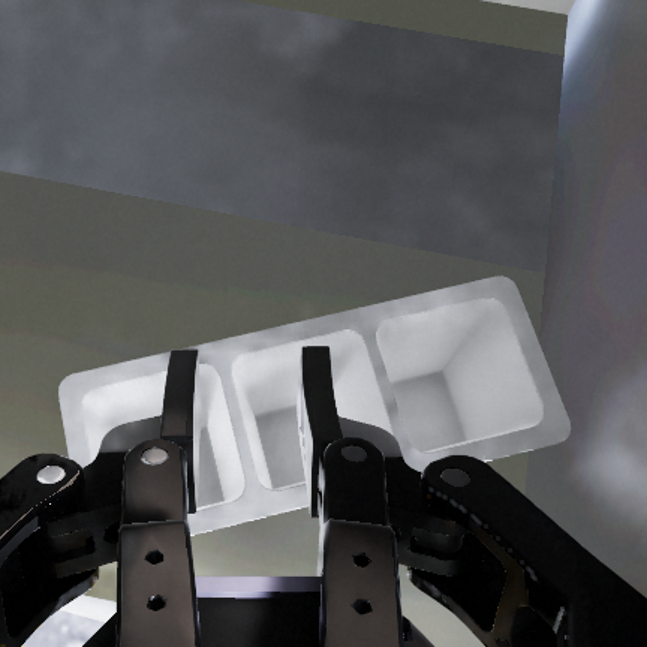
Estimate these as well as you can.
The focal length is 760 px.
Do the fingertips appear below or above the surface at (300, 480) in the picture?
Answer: In the picture, the fingertips are above the surface at (300, 480).
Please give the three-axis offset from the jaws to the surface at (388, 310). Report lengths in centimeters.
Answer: Along the gripper's own axes, the surface at (388, 310) is offset from the fingertips by 4.0 centimeters to the right, 0.1 centimeters up and 3.5 centimeters forward.
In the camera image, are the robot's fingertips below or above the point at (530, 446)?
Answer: In the camera image, the robot's fingertips are above the point at (530, 446).
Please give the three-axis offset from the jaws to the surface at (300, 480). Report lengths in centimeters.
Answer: Along the gripper's own axes, the surface at (300, 480) is offset from the fingertips by 1.7 centimeters to the right, 6.6 centimeters down and 3.8 centimeters forward.
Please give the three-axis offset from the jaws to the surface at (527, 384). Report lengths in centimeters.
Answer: Along the gripper's own axes, the surface at (527, 384) is offset from the fingertips by 7.9 centimeters to the right, 1.5 centimeters down and 2.1 centimeters forward.
